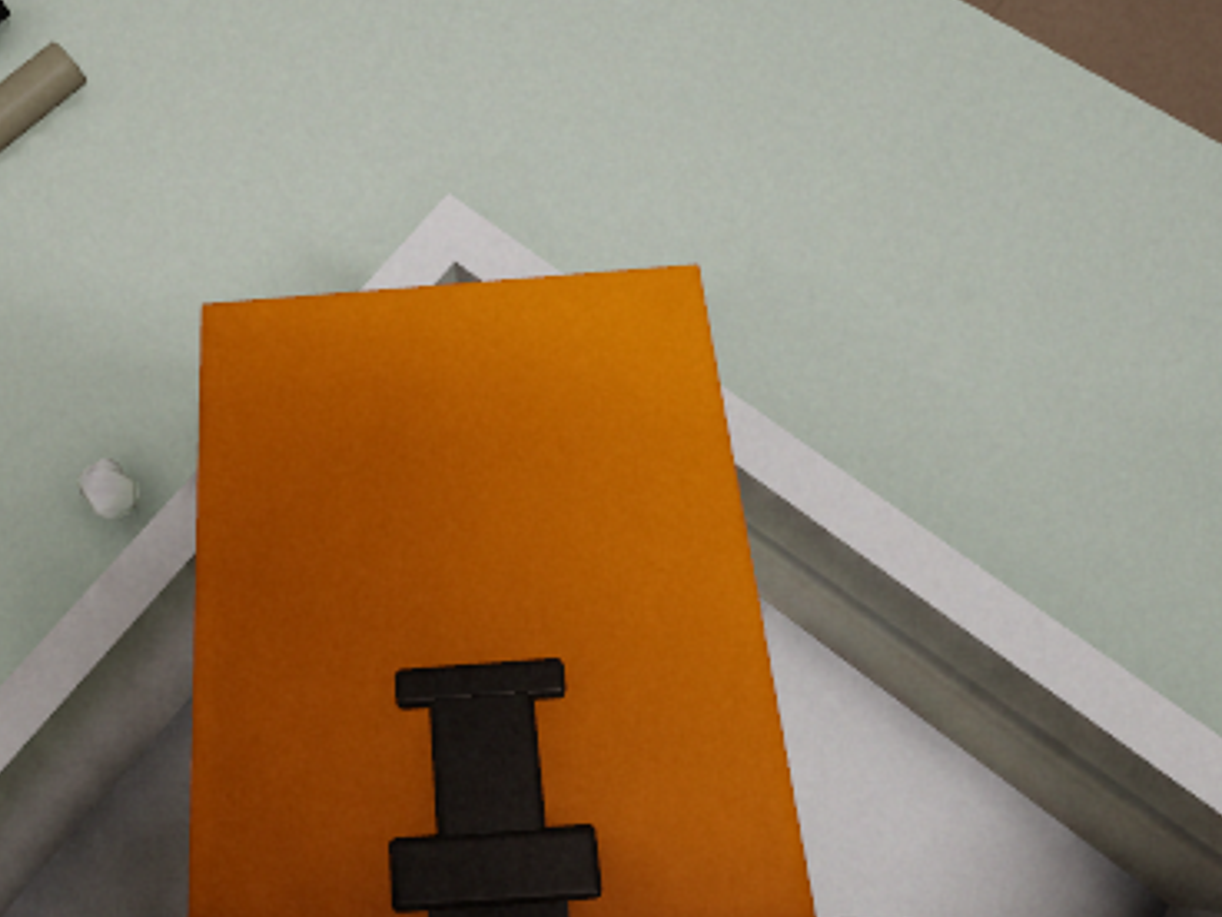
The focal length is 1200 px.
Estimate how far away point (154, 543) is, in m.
0.165
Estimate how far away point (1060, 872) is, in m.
0.191
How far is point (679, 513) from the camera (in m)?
0.097
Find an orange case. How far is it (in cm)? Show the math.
Location: (479, 745)
Edge pixels: (192, 737), (782, 737)
Apparent size = 782 - 192 = 590 px
Real size ≈ 4.4 cm
Distance from the camera = focal length · real size / apparent size = 1200 · 4.4 / 590 = 8.9 cm
